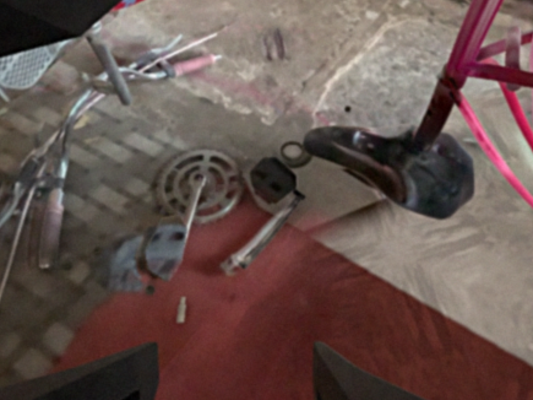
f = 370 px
Tell the distance of the fingers tips to the bicycle crankset at (167,237). (in cm) No need to be exact. Just the number. 41
Horizontal and vertical move so the jaws point at pixel (518,77)? (in cm) No need to be exact. right by 24, up by 12
what's the forward distance to pixel (518,77) from the fingertips along the gripper's pointing direction
(in cm) No need to be exact. Just the number. 27
